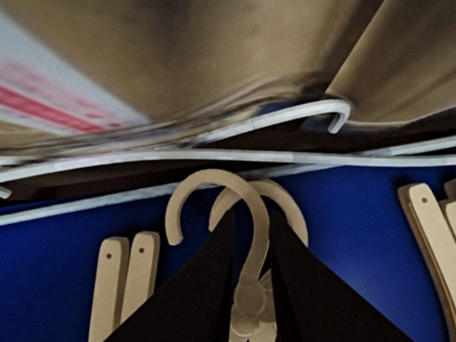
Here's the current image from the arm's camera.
<question>pointing at the spot at pixel x=438, y=169: required horizontal and vertical move
Use a full sentence.</question>
<answer>The gripper is lined up with the spot at pixel x=438, y=169 once it moves 0.097 m right and 0.005 m up.</answer>
<question>0.02 m forward along the gripper axis — would that still leave it short of the spot at pixel x=104, y=133? Yes or no?</question>
<answer>Yes</answer>
<question>Quick check: fingertips to the spot at pixel x=252, y=20, along the approach axis, how far? Use a full sentence.</question>
<answer>Along the tool axis, the spot at pixel x=252, y=20 sits beyond the tool tip by 0.017 m.</answer>
<question>How far forward, along the gripper's axis, is the spot at pixel x=438, y=169 from the tips of the jaws? Use a full sentence.</question>
<answer>Along the gripper's pointing direction, the spot at pixel x=438, y=169 lies ahead of the fingertips by 0.037 m.</answer>
